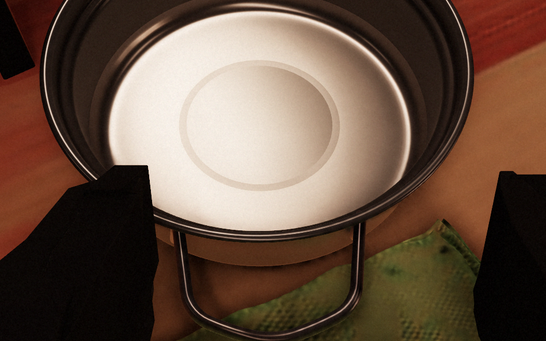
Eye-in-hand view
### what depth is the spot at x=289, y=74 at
Looks like 18.5 centimeters.

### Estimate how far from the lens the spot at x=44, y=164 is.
16.8 centimeters.

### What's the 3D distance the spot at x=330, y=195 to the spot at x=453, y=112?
My estimate is 3.7 centimeters.

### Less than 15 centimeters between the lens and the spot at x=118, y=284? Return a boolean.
true

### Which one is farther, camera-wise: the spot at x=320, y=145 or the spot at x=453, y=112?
The farther one is the spot at x=320, y=145.

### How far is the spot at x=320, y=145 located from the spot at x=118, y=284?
They're about 9.8 centimeters apart.

